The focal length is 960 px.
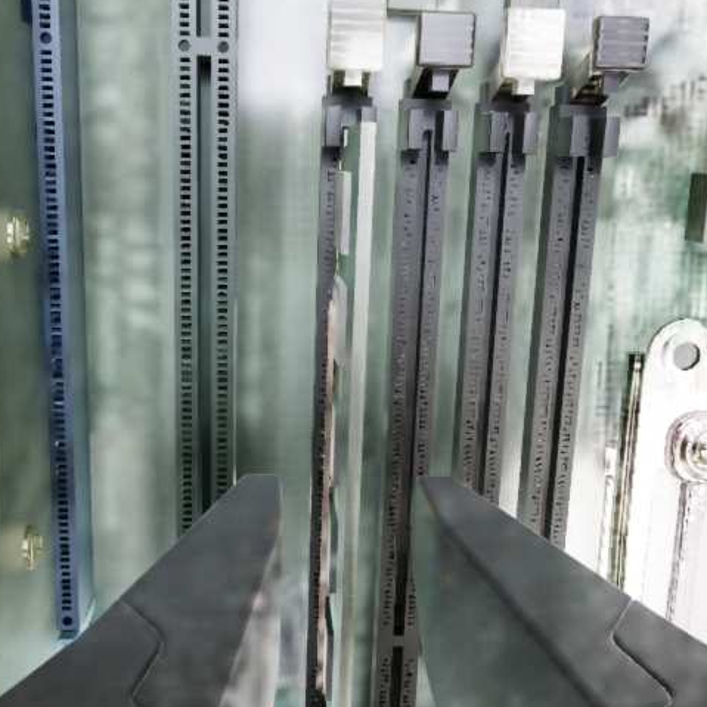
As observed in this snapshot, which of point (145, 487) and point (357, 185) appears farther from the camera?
point (145, 487)

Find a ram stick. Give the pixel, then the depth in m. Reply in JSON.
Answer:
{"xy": [334, 633], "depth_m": 0.120}

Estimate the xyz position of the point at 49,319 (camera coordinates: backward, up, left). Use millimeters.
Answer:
(-120, 4, 38)

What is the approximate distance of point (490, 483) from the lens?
0.137 meters

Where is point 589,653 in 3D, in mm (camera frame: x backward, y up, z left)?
(-69, -21, -17)

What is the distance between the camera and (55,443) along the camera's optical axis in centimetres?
12.3

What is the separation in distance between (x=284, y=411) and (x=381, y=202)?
3.2cm

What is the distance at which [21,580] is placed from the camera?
4.31 inches

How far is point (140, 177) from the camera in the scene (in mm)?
129

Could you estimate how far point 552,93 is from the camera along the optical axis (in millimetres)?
132

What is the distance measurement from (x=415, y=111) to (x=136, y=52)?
3.7cm

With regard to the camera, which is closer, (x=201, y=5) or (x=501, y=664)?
(x=501, y=664)

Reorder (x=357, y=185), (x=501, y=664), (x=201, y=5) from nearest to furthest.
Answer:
(x=501, y=664) < (x=357, y=185) < (x=201, y=5)

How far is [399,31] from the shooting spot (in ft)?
0.421

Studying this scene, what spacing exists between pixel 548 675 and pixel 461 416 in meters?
0.067

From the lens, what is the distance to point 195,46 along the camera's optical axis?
11.6 centimetres

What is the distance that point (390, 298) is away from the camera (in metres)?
0.134

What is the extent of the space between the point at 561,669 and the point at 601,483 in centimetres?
7.9
